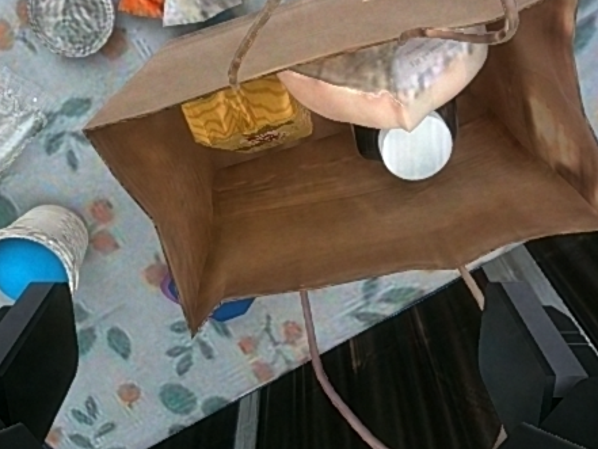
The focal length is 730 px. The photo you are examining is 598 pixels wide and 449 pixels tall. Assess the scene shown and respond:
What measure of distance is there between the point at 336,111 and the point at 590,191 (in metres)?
0.128

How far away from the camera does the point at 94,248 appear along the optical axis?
60.3 centimetres

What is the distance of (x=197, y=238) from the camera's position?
0.410 meters

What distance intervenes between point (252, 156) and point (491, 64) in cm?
20.2

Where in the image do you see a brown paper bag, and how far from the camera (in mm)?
(524, 148), 434 mm

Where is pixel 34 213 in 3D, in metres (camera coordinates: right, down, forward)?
(-0.203, -0.008, 0.558)

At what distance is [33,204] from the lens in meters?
0.587

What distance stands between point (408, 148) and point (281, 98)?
8.1 centimetres

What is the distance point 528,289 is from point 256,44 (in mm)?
258

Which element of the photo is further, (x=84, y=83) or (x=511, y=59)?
(x=84, y=83)

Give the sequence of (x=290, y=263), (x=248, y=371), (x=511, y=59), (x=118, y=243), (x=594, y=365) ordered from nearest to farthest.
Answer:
(x=594, y=365), (x=290, y=263), (x=511, y=59), (x=118, y=243), (x=248, y=371)

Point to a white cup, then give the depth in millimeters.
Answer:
(42, 229), 527 millimeters

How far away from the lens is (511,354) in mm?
132

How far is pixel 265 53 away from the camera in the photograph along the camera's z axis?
337 mm

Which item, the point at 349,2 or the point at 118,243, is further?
the point at 118,243

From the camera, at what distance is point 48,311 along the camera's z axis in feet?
0.444

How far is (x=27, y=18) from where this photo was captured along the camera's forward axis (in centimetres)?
51.0

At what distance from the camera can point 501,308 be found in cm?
13.9

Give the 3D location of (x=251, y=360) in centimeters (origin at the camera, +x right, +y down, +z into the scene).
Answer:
(-4.2, 12.1, 64.8)
